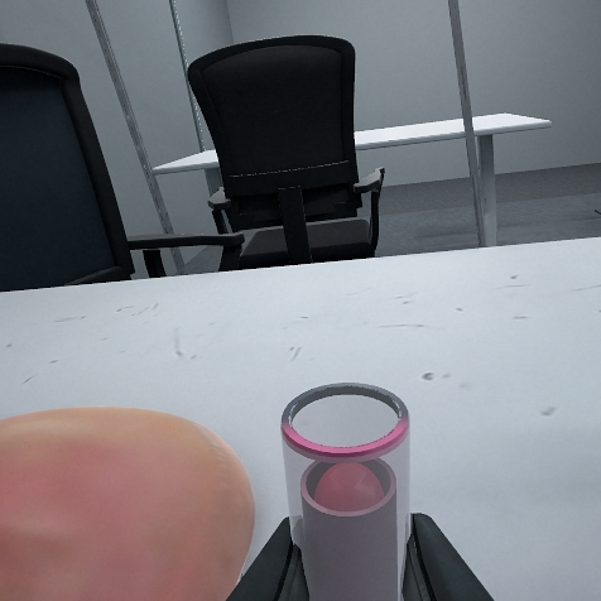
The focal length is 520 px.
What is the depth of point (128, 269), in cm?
120.2
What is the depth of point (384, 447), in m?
0.069
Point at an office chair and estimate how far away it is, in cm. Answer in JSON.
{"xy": [250, 102], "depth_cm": 145.9}
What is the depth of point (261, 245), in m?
1.821
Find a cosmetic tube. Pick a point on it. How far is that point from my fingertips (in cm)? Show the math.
Where the fingertips would meet: pixel (352, 548), depth ≈ 9.1 cm
Cosmetic tube: pixel (347, 445), depth ≈ 6.9 cm
Forward = object depth - fingertip depth = 6.9 - 9.1 = -2.2 cm
Right of the fingertips ≈ -0.1 cm
Down from the fingertips ≈ -2.4 cm
Total distance = sqrt(forward^2 + right^2 + down^2) = sqrt((-2.2)^2 + (-0.1)^2 + (-2.4)^2) = 3.3 cm
